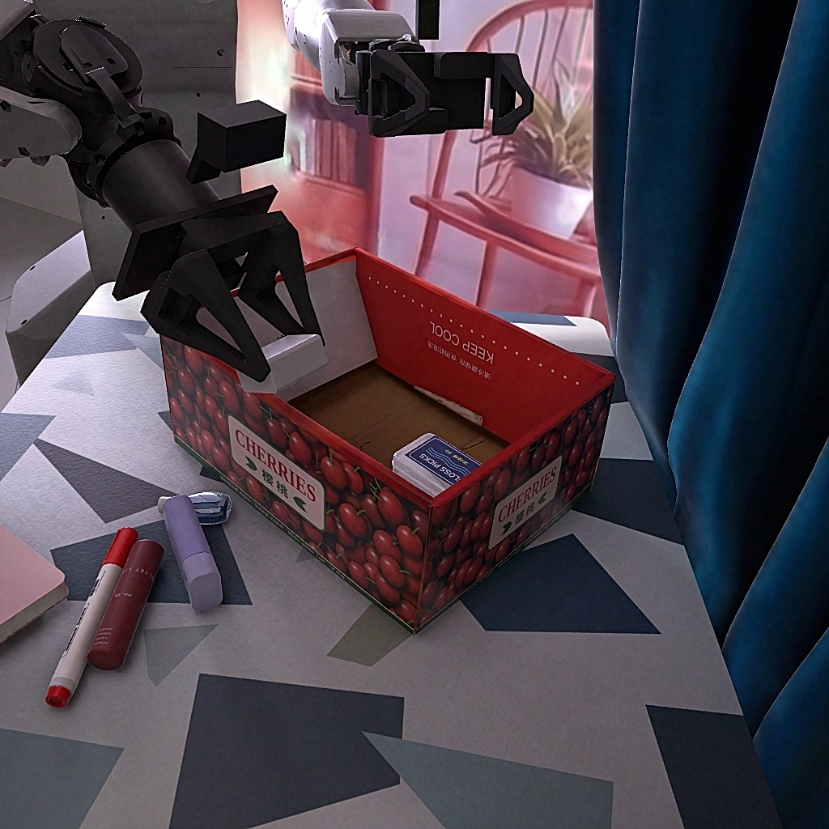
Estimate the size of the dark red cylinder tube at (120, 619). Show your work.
Real size ≈ 9.6 cm
Endpoints: (100, 669), (154, 541)
Apparent size = √((154 − 100)² + (669 − 541)²) = 139 px
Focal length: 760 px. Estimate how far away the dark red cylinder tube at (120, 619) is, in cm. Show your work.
Distance from the camera = focal length × real size / apparent size = 760 × 9.6 / 139 = 52.5 cm
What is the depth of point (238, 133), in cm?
39.2
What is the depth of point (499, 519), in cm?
53.2
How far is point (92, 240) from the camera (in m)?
0.891
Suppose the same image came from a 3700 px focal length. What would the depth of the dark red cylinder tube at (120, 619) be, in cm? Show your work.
Distance from the camera = focal length × real size / apparent size = 3700 × 9.6 / 139 = 255.5 cm
